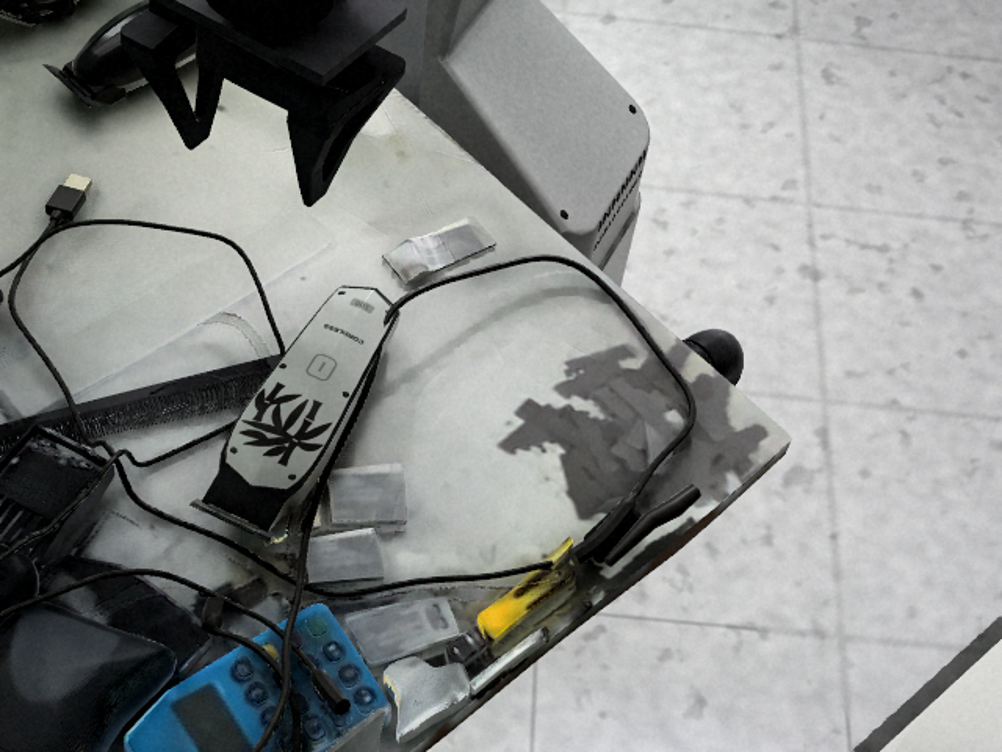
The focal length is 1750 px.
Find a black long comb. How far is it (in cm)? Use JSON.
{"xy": [241, 373], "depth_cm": 86.6}
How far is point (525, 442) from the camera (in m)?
0.864
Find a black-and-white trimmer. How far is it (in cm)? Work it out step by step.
Position in the image: (296, 403)
Edges: (261, 384), (342, 430)
Apparent span = sqrt((342 - 261)^2 + (430 - 384)^2) = 93 px
Real span ≈ 4.3 cm
Depth = focal length * real span / apparent span = 1750 * 4.3 / 93 = 80.9 cm
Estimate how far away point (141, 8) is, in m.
0.972
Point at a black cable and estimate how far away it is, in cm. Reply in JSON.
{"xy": [315, 591], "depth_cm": 79.4}
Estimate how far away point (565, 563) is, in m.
0.825
